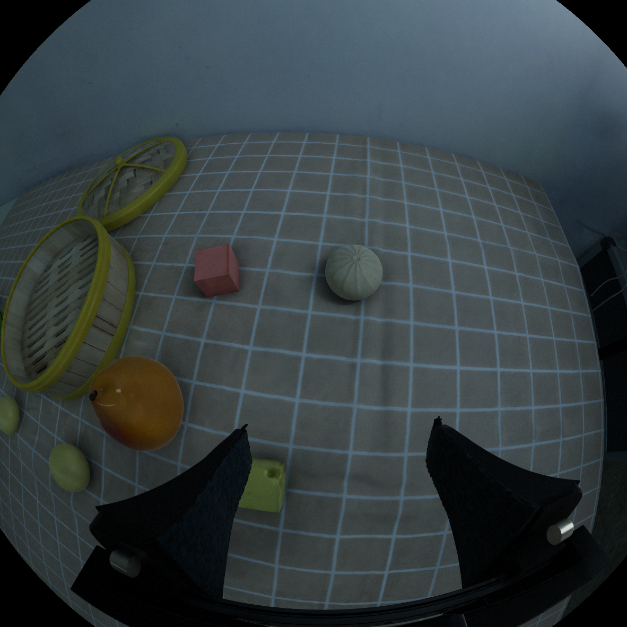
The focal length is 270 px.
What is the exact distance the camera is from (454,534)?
67mm

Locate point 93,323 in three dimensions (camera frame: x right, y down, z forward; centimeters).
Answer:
(-20.8, 1.0, 19.4)

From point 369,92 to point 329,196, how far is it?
181mm

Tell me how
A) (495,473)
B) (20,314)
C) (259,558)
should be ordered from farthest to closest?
(20,314), (259,558), (495,473)

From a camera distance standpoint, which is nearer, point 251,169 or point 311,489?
point 311,489

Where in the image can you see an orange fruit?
[118,391]

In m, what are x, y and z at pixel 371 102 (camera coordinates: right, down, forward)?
(0.080, -0.304, 0.295)

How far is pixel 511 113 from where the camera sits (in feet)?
0.785

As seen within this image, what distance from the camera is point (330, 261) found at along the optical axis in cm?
22.8

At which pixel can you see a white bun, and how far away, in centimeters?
(344,273), 21.8 centimeters

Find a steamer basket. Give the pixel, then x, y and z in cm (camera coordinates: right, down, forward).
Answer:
[98,276], at (-20.4, -3.5, 19.7)

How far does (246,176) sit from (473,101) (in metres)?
0.345

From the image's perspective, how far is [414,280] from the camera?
0.251 metres

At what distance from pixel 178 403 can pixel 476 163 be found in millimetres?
510

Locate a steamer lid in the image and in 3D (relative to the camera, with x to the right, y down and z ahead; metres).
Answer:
(122,198), at (-0.276, -0.164, 0.292)

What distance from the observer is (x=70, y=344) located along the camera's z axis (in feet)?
0.559

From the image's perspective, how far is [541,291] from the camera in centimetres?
24.4

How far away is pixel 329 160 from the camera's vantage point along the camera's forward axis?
32.7 centimetres

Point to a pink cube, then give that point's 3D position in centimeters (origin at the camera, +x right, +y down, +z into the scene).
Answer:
(209, 260), at (-9.4, -4.7, 22.7)

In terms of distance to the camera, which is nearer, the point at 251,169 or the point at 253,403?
the point at 253,403

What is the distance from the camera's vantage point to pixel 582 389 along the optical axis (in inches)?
7.64

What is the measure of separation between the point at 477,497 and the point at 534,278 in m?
0.308
